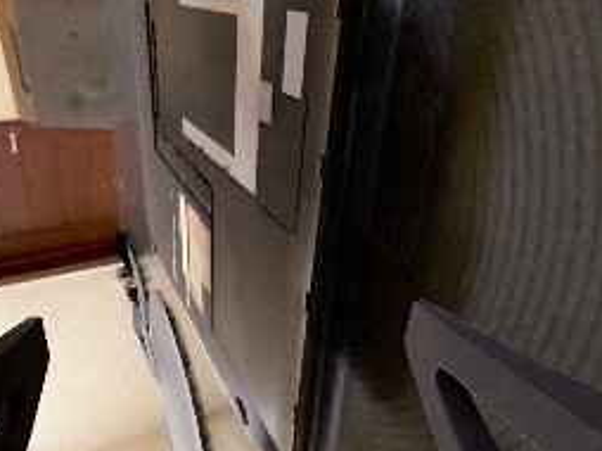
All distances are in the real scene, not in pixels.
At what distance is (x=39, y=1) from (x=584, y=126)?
1174mm

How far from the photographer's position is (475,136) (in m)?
0.129

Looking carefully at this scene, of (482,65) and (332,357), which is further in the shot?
(332,357)

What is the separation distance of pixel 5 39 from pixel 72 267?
1.026 m

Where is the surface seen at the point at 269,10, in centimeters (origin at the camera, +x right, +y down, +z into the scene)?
(-1.2, -7.4, 14.5)

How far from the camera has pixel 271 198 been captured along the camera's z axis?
17.4 centimetres

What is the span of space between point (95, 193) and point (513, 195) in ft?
5.921

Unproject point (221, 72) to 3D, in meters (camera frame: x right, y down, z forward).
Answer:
(-0.036, -0.068, 0.185)

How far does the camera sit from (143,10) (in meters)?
0.275

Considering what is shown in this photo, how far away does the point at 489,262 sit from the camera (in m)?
0.136

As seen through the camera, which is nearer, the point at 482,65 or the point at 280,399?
the point at 482,65

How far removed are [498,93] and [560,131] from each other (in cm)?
1.7

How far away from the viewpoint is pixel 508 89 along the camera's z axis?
11.8cm

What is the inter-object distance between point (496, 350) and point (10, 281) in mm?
1969

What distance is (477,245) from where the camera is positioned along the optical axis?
0.452 feet

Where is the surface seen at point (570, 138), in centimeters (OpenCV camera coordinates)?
(5.6, -2.0, 10.9)

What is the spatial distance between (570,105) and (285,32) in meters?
0.079

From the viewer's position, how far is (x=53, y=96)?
1100 mm

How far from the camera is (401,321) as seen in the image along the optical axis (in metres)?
0.175

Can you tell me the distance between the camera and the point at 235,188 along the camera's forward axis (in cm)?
19.9
